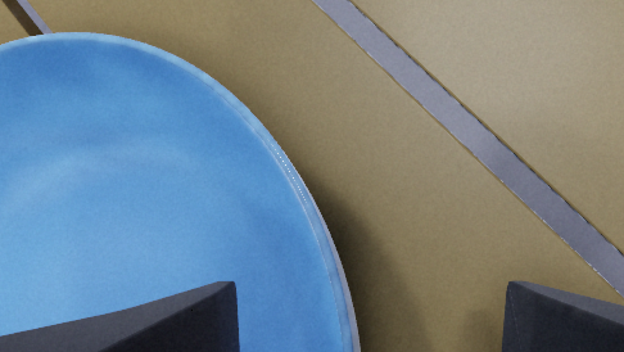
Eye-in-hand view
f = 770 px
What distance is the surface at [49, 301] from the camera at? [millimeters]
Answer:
About 176mm
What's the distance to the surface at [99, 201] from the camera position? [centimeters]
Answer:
About 17.5cm
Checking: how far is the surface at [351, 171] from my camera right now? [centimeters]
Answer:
About 15.4cm
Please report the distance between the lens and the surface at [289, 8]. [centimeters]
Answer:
About 16.7cm
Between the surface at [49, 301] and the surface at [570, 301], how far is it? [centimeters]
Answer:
About 12.6cm
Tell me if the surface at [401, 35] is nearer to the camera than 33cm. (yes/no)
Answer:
Yes
